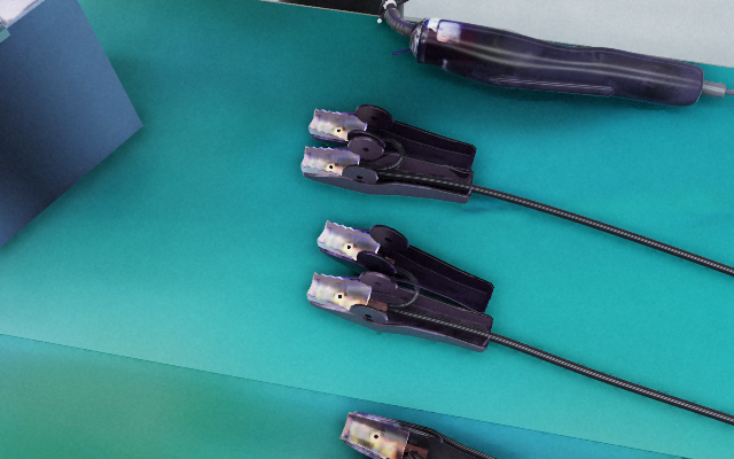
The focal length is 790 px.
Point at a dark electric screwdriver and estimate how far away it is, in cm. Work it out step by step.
Position in the image: (443, 48)
Edges: (410, 41), (721, 98)
Span in pixels = sqrt((721 - 410)**2 + (98 - 41)**2) = 316 px
Actual span ~ 22.2 cm
Distance from the camera = focal length * actual span / span in pixels = 790 * 22.2 / 316 = 55.5 cm
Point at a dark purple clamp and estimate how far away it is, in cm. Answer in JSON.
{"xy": [422, 165], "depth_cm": 54.0}
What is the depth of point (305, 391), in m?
0.492
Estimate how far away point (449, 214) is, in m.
0.538
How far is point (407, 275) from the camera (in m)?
0.501
